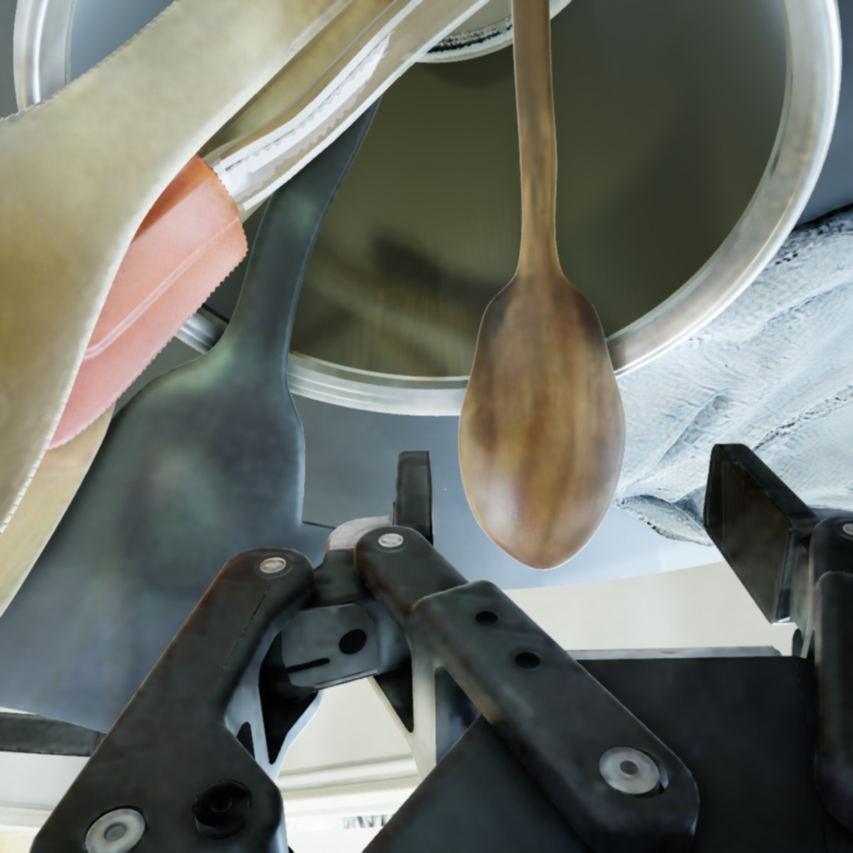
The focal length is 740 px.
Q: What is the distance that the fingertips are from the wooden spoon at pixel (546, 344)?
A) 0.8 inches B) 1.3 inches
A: B
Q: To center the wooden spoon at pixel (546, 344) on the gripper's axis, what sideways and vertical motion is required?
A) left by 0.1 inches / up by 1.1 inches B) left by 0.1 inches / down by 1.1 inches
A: A
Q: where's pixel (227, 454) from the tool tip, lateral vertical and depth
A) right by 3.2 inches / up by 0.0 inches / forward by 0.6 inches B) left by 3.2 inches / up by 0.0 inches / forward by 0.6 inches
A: B
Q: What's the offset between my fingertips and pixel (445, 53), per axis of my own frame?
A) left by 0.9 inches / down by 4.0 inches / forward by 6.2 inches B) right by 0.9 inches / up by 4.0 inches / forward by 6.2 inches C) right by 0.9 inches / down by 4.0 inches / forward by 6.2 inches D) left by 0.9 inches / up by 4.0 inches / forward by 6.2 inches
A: D
